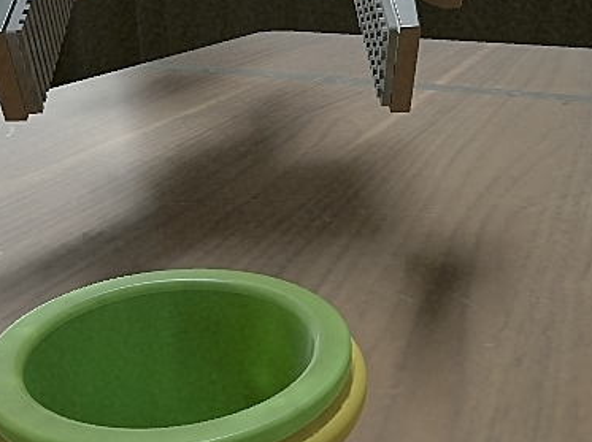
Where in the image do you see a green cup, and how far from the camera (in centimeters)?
(116,387), 13.4 centimeters

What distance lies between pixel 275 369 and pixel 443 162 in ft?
0.740

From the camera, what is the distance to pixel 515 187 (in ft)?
1.008

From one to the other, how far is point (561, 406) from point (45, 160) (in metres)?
0.252

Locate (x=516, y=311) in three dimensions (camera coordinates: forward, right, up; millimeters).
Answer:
(210, 59, -24)

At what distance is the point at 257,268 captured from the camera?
239mm

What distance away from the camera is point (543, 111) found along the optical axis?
43.2cm

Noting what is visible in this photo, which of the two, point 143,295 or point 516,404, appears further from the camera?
point 516,404

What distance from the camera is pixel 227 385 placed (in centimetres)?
13.8

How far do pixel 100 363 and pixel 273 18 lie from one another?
6.154ft

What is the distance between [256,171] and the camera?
0.330 meters

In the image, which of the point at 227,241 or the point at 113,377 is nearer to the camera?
the point at 113,377

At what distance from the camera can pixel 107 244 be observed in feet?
0.846

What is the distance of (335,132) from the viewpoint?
15.41 inches

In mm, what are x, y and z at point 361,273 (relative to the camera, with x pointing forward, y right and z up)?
(234, 19, -15)

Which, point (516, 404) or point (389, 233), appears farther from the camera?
point (389, 233)

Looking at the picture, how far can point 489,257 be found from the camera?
24.4 cm

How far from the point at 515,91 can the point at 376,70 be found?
320 millimetres
